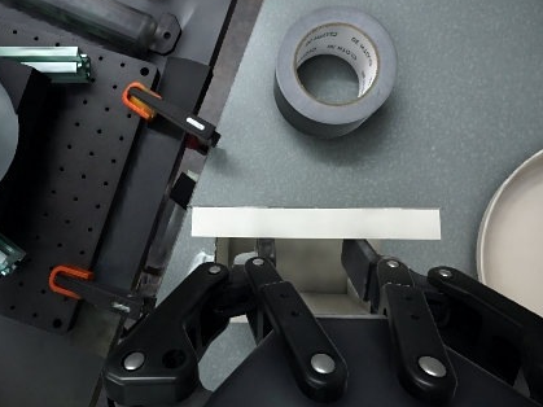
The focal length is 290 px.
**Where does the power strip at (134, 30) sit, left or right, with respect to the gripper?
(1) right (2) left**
2

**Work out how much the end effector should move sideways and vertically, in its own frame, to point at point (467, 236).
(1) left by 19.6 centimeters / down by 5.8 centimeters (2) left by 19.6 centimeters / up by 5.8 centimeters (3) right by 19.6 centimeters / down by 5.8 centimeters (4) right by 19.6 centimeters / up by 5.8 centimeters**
3

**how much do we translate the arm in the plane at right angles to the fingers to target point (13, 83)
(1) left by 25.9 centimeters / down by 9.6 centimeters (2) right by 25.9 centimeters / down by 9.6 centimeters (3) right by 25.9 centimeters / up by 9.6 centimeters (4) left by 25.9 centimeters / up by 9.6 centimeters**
4

